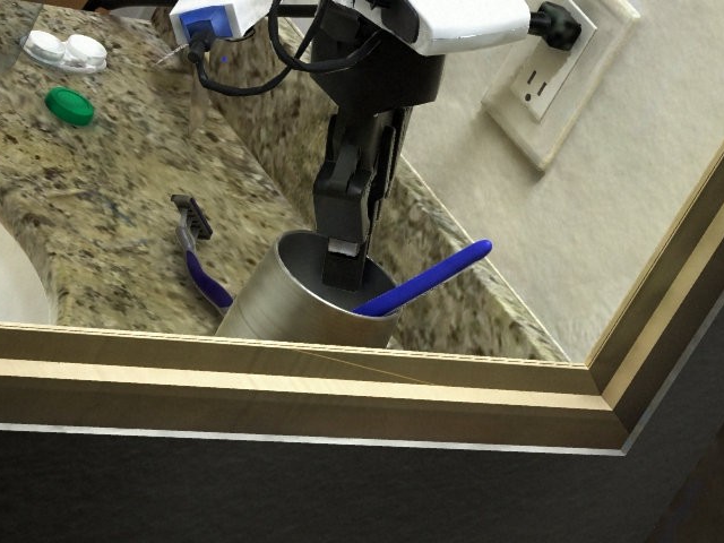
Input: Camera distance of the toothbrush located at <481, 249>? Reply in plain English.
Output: Seen from the camera, the toothbrush located at <481, 249> lies at a depth of 5.1 ft.
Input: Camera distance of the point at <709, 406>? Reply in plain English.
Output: Seen from the camera, the point at <709, 406> lies at a depth of 5.3 ft.
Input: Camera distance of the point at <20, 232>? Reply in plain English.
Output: Seen from the camera, the point at <20, 232> lies at a depth of 5.7 ft.
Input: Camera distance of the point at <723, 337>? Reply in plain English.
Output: Seen from the camera, the point at <723, 337> lies at a depth of 5.2 ft.
